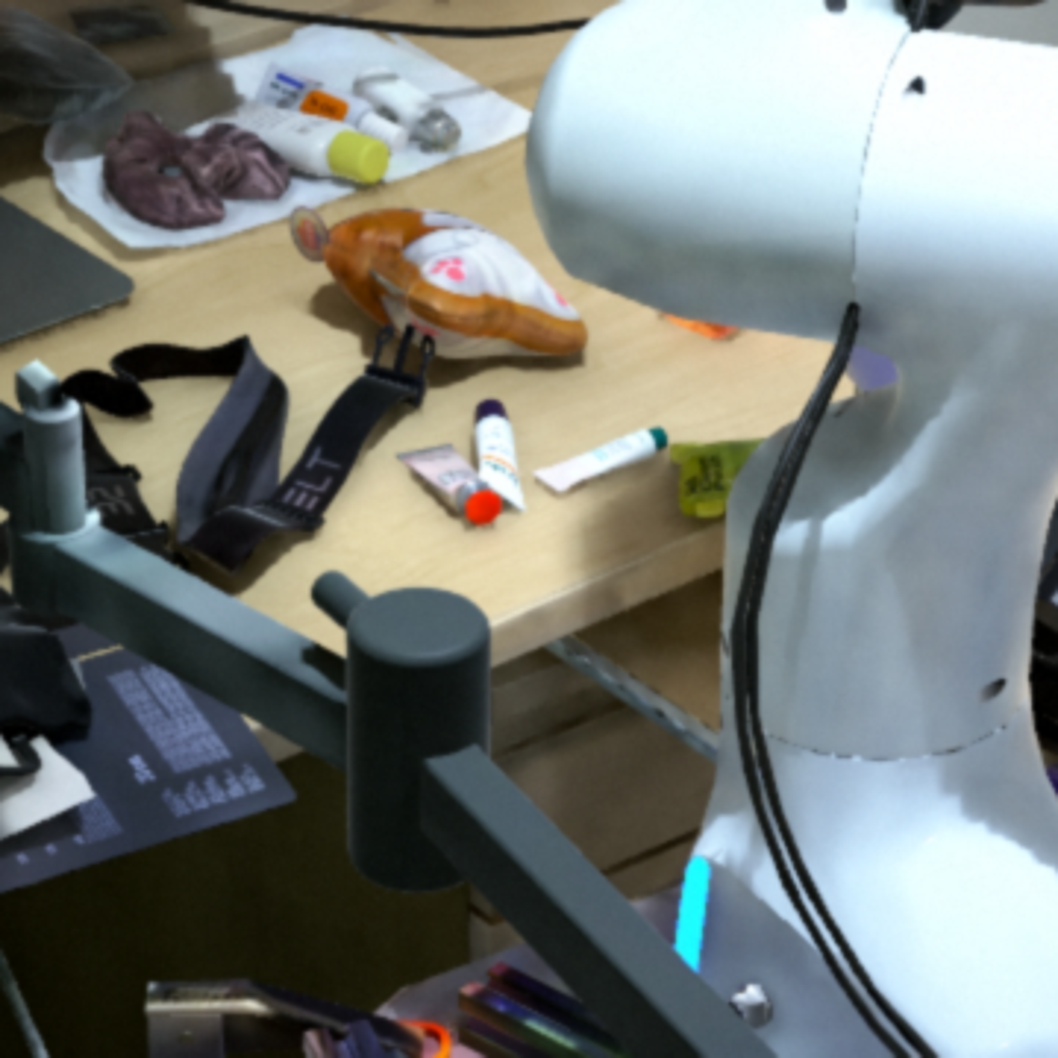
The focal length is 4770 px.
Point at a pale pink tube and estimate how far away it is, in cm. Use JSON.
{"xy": [448, 471], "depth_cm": 228.0}
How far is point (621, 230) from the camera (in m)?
1.58
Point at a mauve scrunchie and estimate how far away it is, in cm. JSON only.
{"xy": [136, 151], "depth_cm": 252.6}
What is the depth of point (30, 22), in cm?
264.8
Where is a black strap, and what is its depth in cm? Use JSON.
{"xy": [221, 533], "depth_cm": 217.7}
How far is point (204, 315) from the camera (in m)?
2.43
